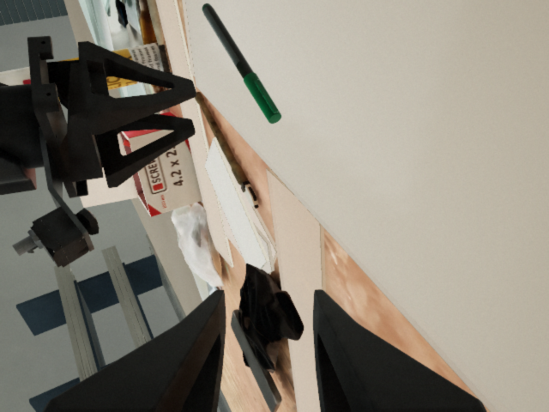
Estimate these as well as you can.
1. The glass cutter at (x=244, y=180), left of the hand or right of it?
Relative to my fingers, the glass cutter at (x=244, y=180) is on my left.
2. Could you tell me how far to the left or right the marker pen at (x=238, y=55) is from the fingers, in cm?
The horizontal offset in the image from the tool tip to the marker pen at (x=238, y=55) is 2.8cm to the left.
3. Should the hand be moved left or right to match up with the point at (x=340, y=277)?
From the hand's current position, the point at (x=340, y=277) is to the right.
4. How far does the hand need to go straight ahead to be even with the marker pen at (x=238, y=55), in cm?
In the gripper's forward direction, the gap from the tips to the marker pen at (x=238, y=55) measures 26.4cm.
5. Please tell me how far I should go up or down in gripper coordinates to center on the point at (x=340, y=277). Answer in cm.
The up/down offset of the point at (x=340, y=277) from the tool axis, in gripper coordinates, is 11.7cm down.
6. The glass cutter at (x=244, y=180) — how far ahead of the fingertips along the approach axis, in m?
The gripper's remaining advance to be level with the glass cutter at (x=244, y=180) is 0.330m.
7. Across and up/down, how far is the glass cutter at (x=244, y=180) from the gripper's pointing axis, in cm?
Aligning the claw with the glass cutter at (x=244, y=180) in the end effector's frame takes 3.1cm to the left and 9.2cm down.
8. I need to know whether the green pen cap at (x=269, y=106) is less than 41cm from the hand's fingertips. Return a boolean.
True
